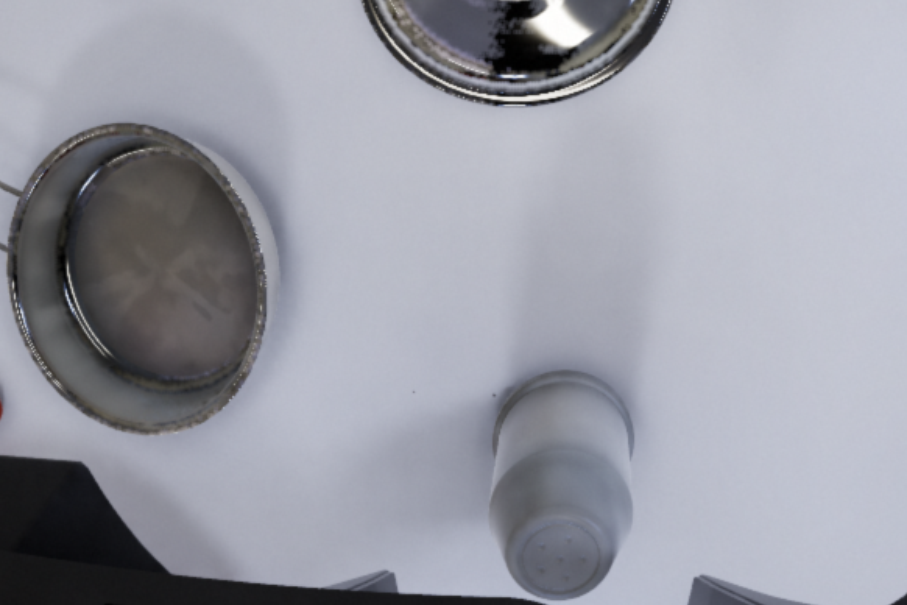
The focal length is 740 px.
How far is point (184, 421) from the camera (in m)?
0.22
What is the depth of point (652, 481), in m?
0.24
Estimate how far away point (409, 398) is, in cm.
23.7
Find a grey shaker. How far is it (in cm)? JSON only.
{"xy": [549, 537], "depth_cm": 16.8}
